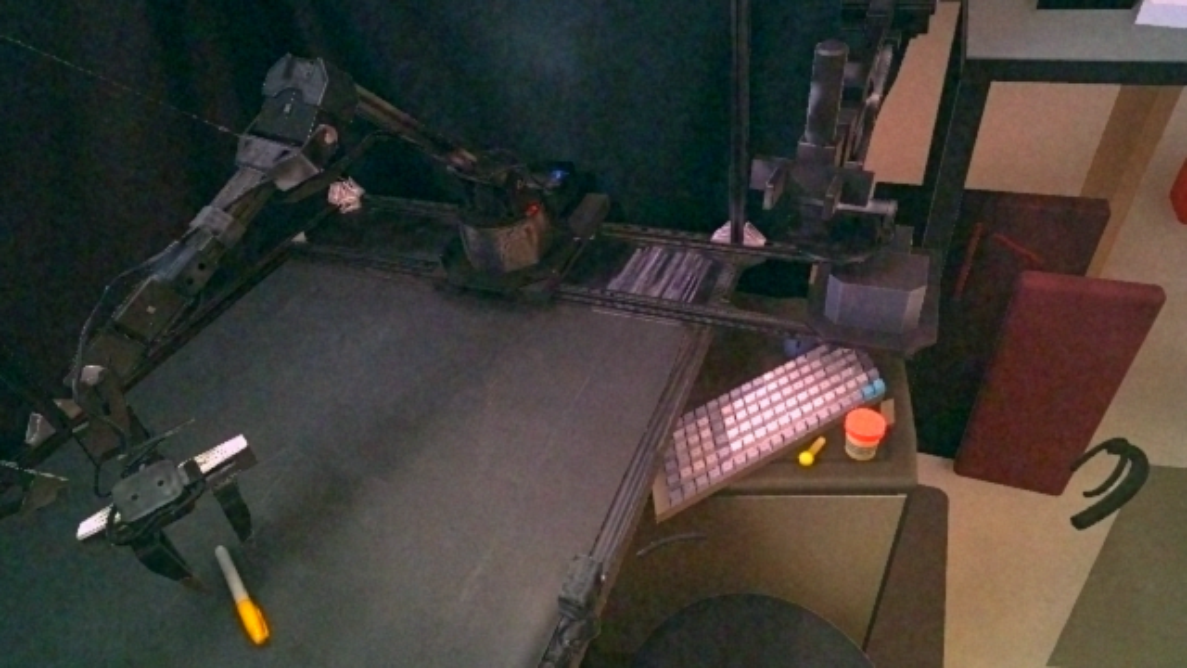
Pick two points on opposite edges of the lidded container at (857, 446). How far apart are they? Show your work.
Actual size ≈ 6.4 cm
Edge pixels: (866, 408), (866, 459)
Size in pixels = 459 − 408 = 51 px
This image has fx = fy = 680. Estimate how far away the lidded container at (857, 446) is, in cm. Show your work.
Depth = focal length × actual size ÷ size in pixels = 680 × 6.4 ÷ 51 = 85.3 cm
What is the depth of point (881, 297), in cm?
79.9
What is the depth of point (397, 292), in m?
1.064
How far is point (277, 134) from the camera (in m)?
0.686
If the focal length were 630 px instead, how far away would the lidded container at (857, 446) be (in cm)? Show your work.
Depth = focal length × actual size ÷ size in pixels = 630 × 6.4 ÷ 51 = 79.1 cm
